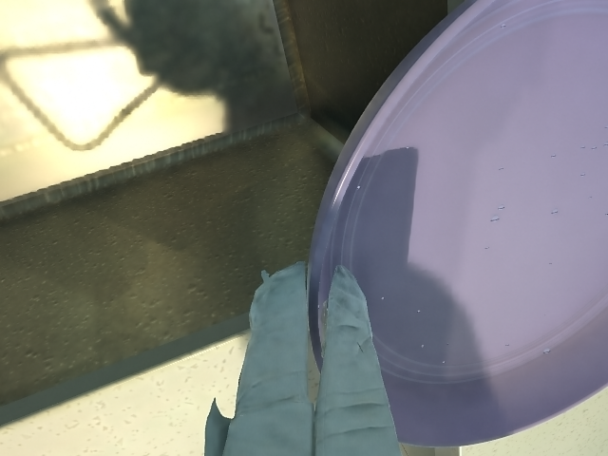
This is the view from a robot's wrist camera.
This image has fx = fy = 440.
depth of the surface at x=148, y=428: 20.8cm.
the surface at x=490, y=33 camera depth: 13.1cm.
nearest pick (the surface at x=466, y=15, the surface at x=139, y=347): The surface at x=466, y=15.
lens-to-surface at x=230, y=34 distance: 33.0cm.
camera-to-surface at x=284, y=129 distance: 37.2cm.
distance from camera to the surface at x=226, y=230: 26.9cm.
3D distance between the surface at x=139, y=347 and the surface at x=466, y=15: 18.7cm.
